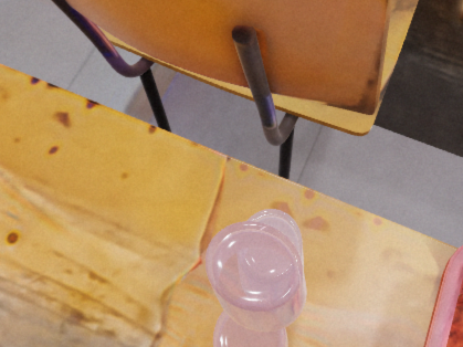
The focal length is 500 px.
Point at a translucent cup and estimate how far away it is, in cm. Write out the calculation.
Position in the image: (238, 253)
Edge pixels: (214, 290), (301, 261)
Size in the image = √((301 - 214)² + (290 - 261)²) = 92 px
True size ≈ 4.8 cm
Depth = focal length × true size / size in the image = 500 × 4.8 / 92 = 26.1 cm
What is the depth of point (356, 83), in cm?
44.7
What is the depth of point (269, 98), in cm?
49.5
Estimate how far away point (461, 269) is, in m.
0.337
